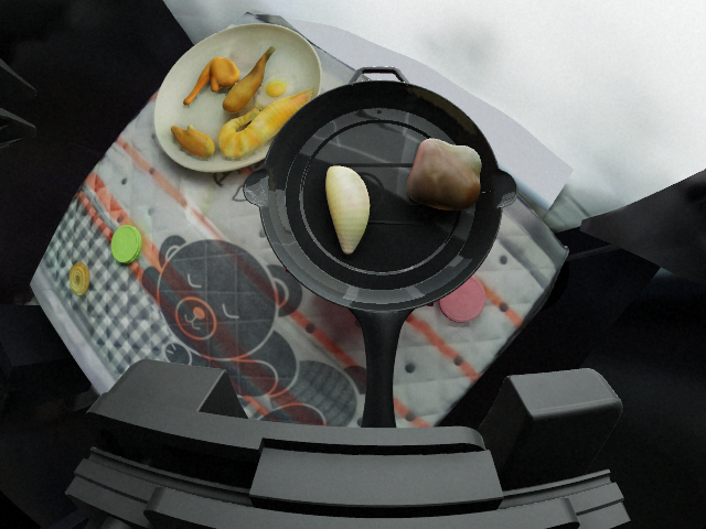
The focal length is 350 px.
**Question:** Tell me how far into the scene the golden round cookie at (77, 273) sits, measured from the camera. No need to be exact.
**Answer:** The depth is 33 centimetres.

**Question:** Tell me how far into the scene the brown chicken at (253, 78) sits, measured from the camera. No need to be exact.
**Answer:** The depth is 33 centimetres.

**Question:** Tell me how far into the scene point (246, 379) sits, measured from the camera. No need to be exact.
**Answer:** The depth is 32 centimetres.

